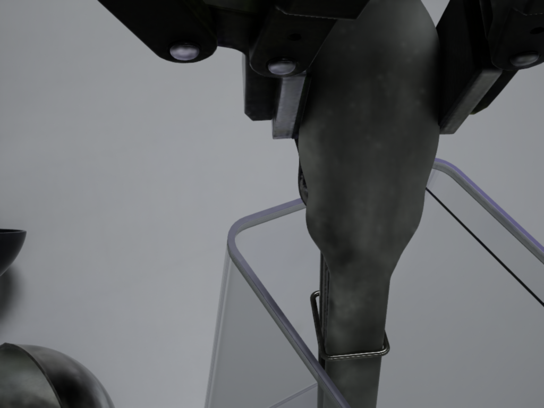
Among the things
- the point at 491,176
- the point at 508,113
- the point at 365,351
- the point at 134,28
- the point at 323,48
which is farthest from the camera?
the point at 508,113

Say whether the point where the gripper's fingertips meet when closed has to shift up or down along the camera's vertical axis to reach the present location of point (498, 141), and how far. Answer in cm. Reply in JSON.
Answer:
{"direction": "up", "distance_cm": 2.9}

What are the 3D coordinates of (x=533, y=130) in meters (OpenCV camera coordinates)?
(0.247, -0.070, 0.609)

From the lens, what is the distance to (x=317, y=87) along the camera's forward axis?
15.1cm

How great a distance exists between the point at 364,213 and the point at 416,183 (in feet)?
0.05

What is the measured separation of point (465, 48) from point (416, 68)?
15mm

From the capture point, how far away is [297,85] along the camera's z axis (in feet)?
0.44

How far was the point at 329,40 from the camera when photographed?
0.483 ft

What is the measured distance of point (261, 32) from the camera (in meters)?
0.11

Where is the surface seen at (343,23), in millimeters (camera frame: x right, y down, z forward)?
(16, -41, 146)

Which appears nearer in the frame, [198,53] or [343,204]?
[198,53]

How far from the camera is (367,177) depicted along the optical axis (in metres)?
0.16

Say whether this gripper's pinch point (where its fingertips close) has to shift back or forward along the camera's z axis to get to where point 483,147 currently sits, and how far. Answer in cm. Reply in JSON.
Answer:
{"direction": "forward", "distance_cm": 40.1}

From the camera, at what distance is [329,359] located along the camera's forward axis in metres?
0.19

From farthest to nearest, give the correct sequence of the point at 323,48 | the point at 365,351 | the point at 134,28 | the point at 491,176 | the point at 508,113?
1. the point at 508,113
2. the point at 491,176
3. the point at 365,351
4. the point at 323,48
5. the point at 134,28

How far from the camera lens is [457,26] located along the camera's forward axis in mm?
142

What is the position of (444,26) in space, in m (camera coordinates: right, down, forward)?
(0.040, -0.041, 0.150)

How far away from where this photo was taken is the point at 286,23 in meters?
0.11

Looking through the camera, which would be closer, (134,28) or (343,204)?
(134,28)

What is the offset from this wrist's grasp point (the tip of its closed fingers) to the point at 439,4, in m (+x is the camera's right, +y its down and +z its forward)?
(0.177, -0.211, 0.598)

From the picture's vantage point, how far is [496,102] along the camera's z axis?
0.63m

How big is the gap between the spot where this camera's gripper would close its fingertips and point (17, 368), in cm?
21.0

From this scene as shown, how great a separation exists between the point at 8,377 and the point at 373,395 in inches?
7.05

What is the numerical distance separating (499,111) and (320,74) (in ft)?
1.70

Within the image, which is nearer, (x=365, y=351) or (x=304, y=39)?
(x=304, y=39)

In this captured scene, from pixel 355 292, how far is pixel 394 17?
7.3 centimetres

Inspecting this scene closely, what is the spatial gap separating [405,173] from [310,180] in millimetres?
23
